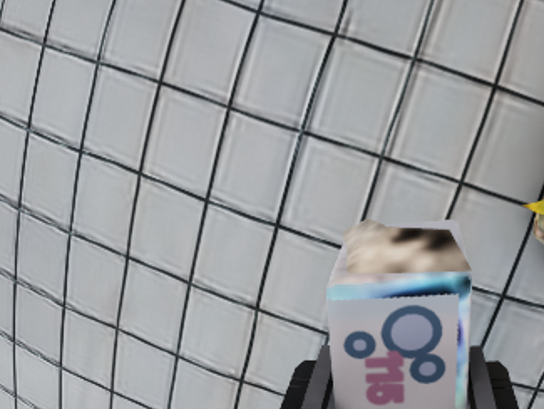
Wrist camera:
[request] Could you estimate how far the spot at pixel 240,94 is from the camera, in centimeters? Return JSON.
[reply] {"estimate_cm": 25.3}
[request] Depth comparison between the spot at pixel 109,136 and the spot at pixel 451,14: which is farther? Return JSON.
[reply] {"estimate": "spot at pixel 109,136"}
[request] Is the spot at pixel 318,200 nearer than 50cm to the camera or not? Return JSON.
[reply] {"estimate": true}
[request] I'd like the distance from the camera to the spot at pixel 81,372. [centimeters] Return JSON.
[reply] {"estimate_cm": 32.4}
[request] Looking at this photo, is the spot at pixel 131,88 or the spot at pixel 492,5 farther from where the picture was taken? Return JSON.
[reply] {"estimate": "spot at pixel 131,88"}
